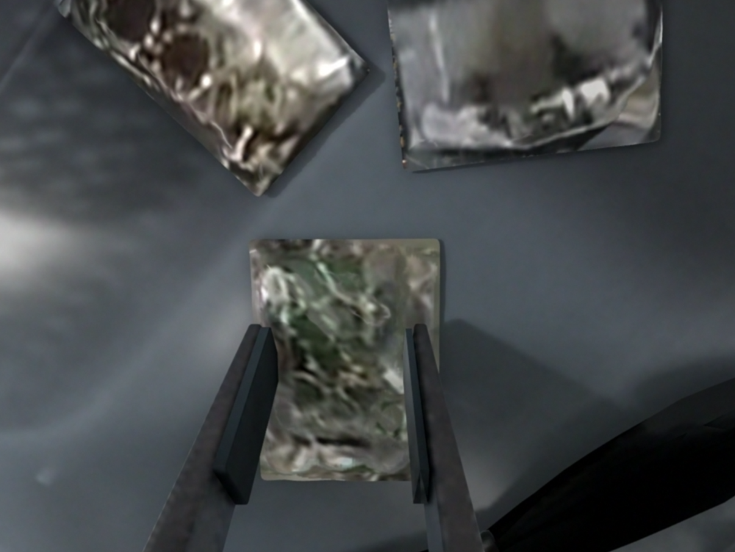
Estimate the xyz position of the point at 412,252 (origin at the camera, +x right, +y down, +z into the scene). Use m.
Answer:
(0.015, -0.008, 0.113)

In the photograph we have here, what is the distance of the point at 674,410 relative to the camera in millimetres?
112

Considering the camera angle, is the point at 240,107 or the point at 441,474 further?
the point at 240,107

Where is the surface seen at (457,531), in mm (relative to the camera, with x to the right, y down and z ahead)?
(17, 48, 64)

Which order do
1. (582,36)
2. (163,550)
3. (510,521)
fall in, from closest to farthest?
(163,550)
(582,36)
(510,521)

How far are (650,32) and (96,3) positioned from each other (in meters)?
0.160

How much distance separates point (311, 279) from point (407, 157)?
0.049m

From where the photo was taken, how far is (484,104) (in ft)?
0.332

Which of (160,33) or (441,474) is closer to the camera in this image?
(441,474)

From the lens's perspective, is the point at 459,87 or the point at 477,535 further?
the point at 459,87

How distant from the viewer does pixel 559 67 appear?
0.102 metres

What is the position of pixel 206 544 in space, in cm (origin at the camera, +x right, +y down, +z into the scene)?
(-3.4, 5.7, 7.2)

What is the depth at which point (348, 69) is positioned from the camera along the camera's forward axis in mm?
105

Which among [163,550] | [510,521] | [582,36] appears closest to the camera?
[163,550]

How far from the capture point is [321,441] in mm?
120

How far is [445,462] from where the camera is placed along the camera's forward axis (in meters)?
0.074

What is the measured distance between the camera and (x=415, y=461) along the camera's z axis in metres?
0.082

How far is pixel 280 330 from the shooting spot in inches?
4.47

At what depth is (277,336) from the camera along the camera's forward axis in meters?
0.114

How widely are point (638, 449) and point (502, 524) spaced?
2.13 inches

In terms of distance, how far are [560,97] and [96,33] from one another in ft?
0.454

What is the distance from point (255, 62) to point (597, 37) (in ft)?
0.328

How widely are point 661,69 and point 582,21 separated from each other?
3.0 cm
